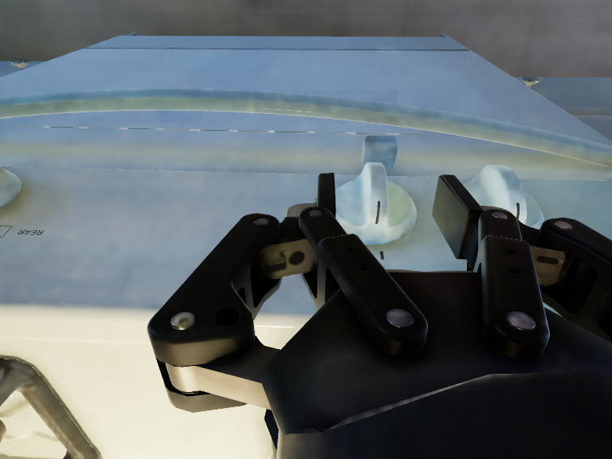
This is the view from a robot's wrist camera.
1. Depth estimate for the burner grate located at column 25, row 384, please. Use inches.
approx. 8.6 inches
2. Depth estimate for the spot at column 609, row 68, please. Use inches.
approx. 36.8 inches
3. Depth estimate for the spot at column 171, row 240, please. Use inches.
approx. 8.6 inches
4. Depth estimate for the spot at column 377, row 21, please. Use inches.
approx. 35.5 inches
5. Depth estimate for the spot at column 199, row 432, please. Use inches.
approx. 10.4 inches
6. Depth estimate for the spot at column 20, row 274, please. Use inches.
approx. 7.9 inches
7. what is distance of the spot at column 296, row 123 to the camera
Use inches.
approx. 14.5 inches
